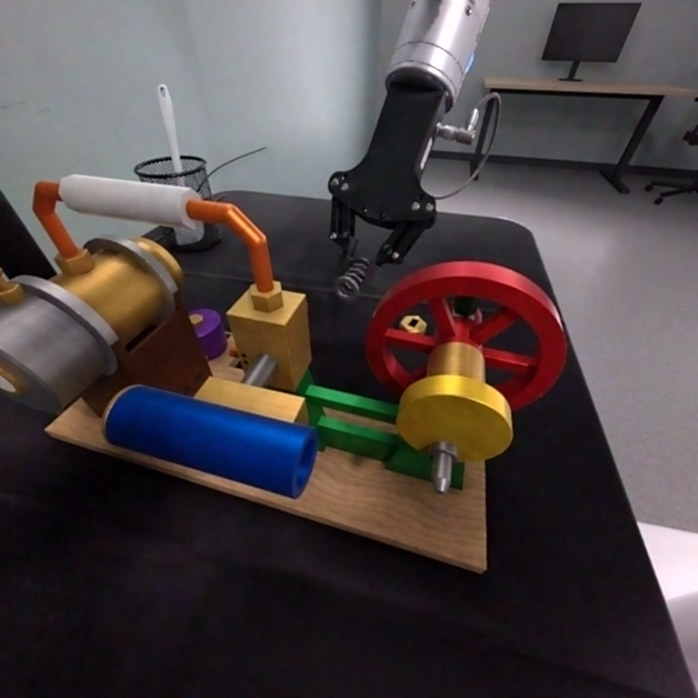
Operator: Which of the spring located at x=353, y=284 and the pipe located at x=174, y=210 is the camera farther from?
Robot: The spring
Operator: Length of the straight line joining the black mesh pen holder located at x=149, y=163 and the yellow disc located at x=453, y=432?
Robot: 51.2 cm
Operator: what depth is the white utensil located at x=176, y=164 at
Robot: 44.4 cm
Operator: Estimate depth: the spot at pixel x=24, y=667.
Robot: 15.9 cm
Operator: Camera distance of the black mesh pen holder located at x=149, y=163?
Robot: 43.4 cm
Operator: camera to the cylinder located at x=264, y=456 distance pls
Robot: 12.0 cm
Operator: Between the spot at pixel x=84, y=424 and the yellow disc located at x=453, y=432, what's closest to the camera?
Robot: The yellow disc located at x=453, y=432
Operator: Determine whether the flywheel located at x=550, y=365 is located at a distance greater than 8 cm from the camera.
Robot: Yep
